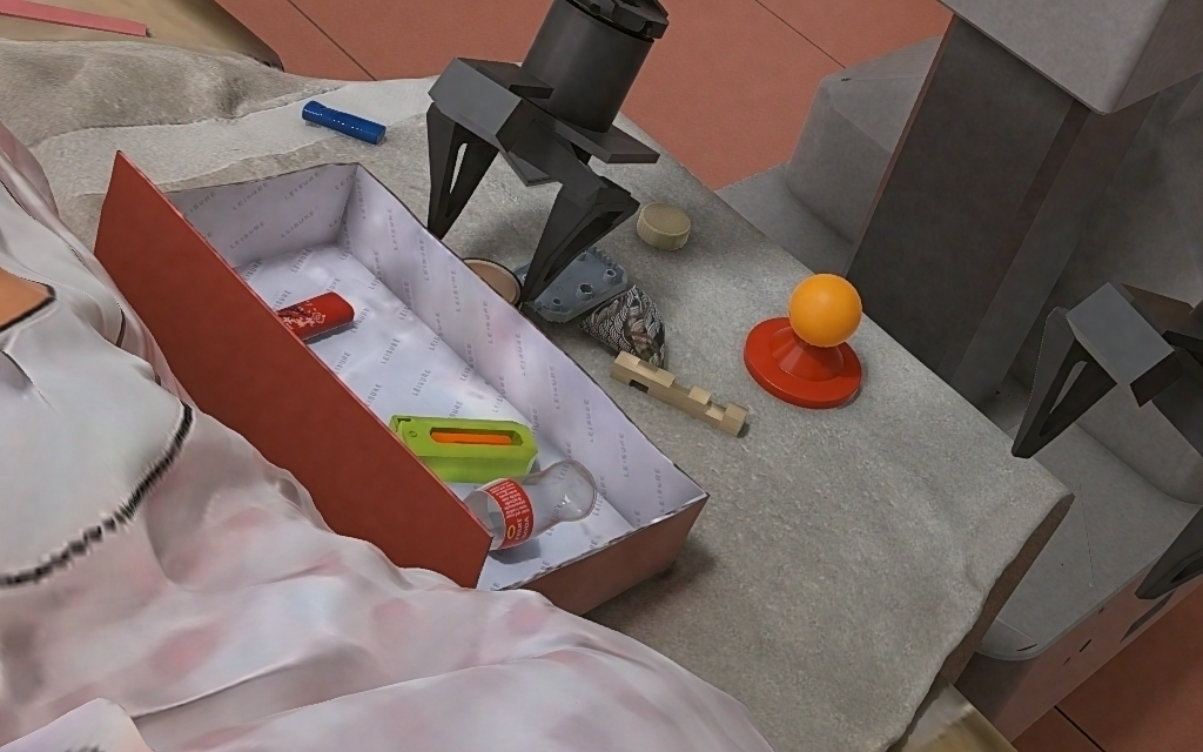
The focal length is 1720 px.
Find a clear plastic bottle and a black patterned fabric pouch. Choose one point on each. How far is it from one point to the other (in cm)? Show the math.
Clear plastic bottle: pixel (505, 514), depth ≈ 80.4 cm
Black patterned fabric pouch: pixel (637, 333), depth ≈ 94.9 cm
Difference across the image ≈ 10.9 cm
Depth difference = 94.9 − 80.4 = 14.5 cm
Total distance = √(difference across the image² + depth difference²) = √(10.9² + 14.5²) = 18.1 cm
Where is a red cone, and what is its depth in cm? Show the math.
Position in the image: (799, 369)
Edges: (746, 342), (857, 389)
Apparent size = √((857 − 746)² + (389 − 342)²) = 121 px
True size ≈ 6.9 cm
Distance = focal length × true size / apparent size = 1720 × 6.9 / 121 = 98.1 cm
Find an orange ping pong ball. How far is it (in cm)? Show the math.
Position in the image: (825, 323)
Edges: (788, 310), (862, 310)
Apparent size = 862 − 788 = 74 px
True size ≈ 4.1 cm
Distance = focal length × true size / apparent size = 1720 × 4.1 / 74 = 95.3 cm
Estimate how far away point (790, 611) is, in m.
0.86
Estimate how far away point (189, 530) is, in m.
0.60
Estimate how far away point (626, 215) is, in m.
0.94
